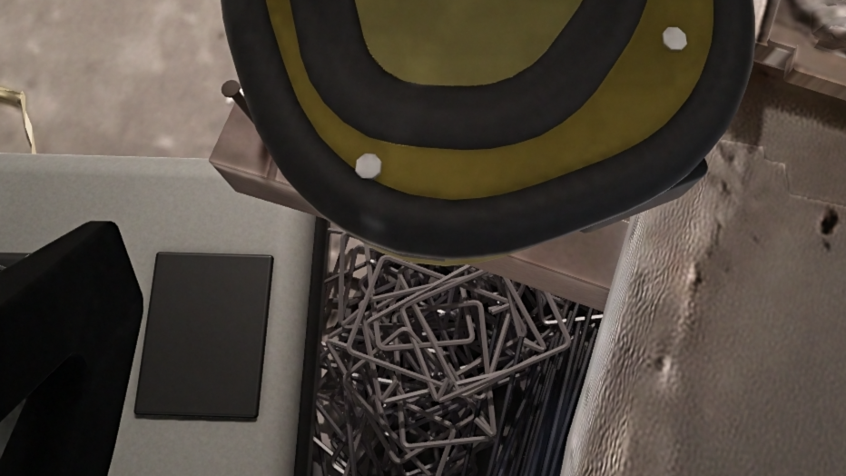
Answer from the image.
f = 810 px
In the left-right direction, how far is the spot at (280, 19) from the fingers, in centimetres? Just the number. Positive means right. -3.0
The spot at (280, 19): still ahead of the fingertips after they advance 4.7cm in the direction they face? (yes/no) no
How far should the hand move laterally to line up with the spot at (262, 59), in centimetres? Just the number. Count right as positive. -3.2
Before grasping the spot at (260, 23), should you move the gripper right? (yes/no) no
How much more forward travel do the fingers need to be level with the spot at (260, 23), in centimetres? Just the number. 2.9
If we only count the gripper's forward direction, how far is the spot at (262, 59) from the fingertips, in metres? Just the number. 0.024
